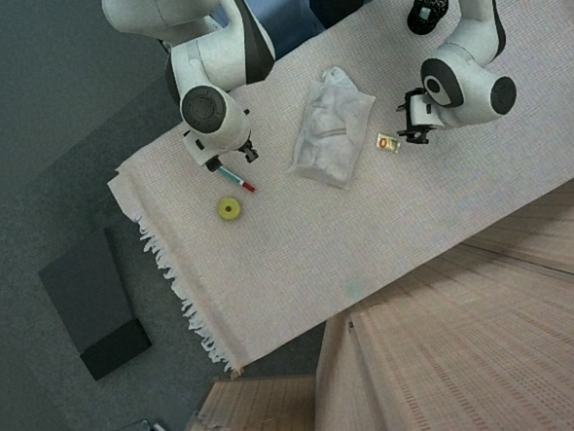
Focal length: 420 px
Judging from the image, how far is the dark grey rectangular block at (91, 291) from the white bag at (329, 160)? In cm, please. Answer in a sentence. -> The distance separating the dark grey rectangular block at (91, 291) and the white bag at (329, 160) is roughly 145.5 cm.
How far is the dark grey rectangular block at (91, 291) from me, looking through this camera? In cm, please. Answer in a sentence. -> The picture puts the dark grey rectangular block at (91, 291) at a depth of 201.2 cm.
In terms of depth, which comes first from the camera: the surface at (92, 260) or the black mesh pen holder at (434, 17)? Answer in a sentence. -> Checking the surface at (92, 260) against the black mesh pen holder at (434, 17), the one with less depth is the black mesh pen holder at (434, 17).
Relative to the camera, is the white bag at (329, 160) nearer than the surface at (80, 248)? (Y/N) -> Y
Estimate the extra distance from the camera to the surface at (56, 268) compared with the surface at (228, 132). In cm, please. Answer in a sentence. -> The surface at (56, 268) is more remote from the camera than the surface at (228, 132) by 135.6 cm.
